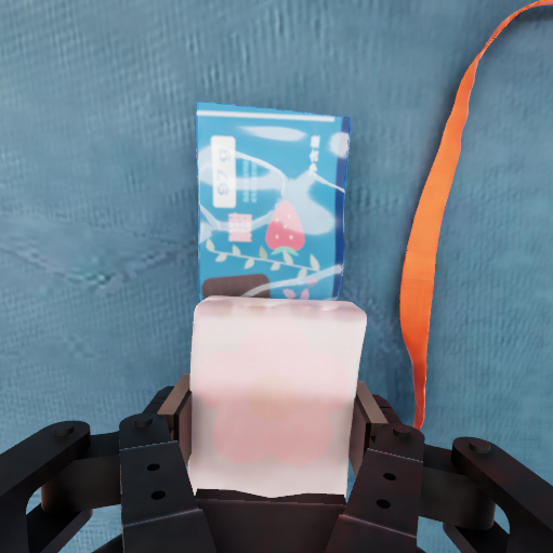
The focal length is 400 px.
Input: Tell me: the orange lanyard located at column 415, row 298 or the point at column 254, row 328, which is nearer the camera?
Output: That's the point at column 254, row 328.
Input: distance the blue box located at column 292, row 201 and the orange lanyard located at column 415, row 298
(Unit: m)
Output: roughly 0.080 metres
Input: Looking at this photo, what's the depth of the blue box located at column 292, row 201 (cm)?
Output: Its depth is about 15.0 centimetres.
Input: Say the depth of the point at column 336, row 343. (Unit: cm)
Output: Approximately 12.8 centimetres.
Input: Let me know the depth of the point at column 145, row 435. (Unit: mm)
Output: I'd say 99 millimetres.
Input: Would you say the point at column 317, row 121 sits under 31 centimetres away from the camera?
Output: yes
